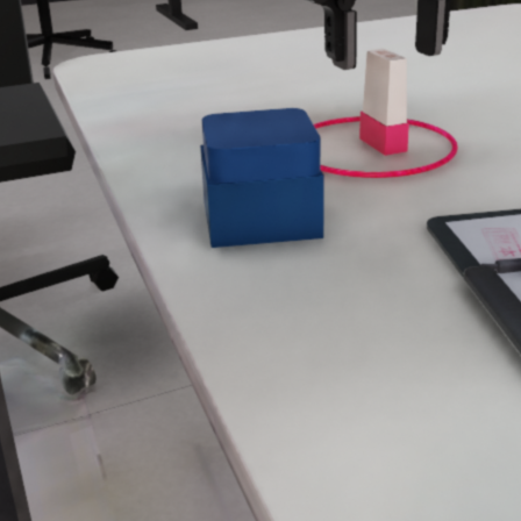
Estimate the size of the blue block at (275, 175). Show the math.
Real span ≈ 6.3 cm
Edge pixels: (202, 181), (322, 172)
Span in pixels = √((322 − 202)² + (181 − 172)²) = 120 px
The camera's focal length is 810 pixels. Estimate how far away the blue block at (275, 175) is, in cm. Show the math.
Depth = focal length × real span ÷ span in pixels = 810 × 6.3 ÷ 120 = 42.5 cm
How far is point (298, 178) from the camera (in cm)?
42.3
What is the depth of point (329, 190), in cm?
50.0
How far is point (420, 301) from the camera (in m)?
0.378
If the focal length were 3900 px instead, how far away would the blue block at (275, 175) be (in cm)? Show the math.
Depth = focal length × real span ÷ span in pixels = 3900 × 6.3 ÷ 120 = 204.8 cm
